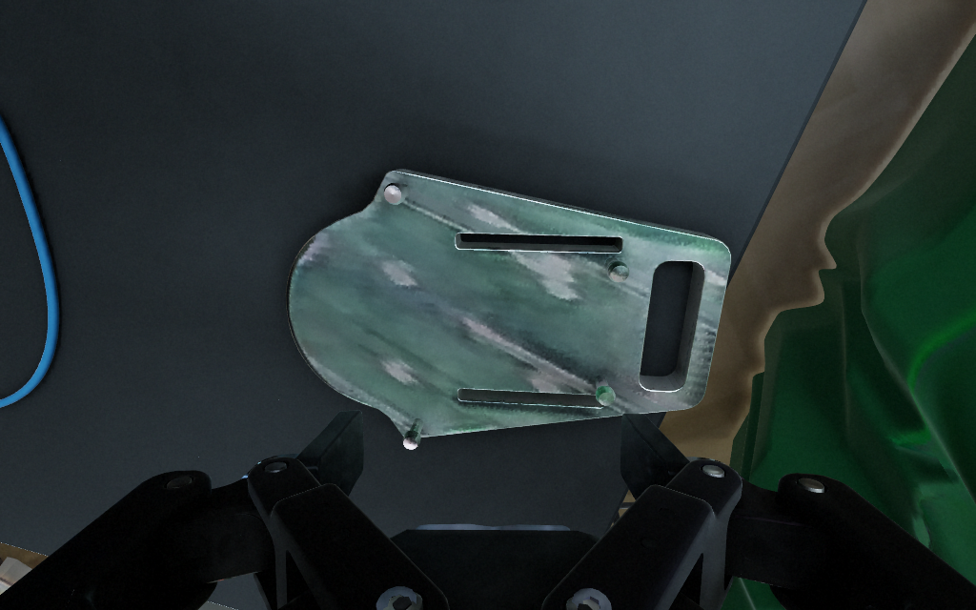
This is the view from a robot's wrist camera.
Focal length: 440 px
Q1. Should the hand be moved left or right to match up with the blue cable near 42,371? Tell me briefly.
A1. Going by the photo, left.

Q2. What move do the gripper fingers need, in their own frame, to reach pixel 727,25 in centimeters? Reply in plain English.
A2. 13.1 centimetres to the right, 18.6 centimetres up and 10.7 centimetres forward, gripper frame.

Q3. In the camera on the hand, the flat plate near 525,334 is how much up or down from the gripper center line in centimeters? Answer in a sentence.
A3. Moving 0.9 centimetres up aligns it.

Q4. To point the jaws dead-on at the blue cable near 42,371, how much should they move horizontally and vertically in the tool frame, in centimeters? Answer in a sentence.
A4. The alignment correction needed for the blue cable near 42,371 in the gripper's frame is 35.5 centimetres to the left and 3.2 centimetres down.

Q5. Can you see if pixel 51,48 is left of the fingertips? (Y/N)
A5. Y

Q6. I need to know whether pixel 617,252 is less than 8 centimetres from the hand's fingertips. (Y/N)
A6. N

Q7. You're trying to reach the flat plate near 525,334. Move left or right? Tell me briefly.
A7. The flat plate near 525,334? right.

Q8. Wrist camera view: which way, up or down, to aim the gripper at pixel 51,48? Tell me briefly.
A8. Up, in the camera frame.

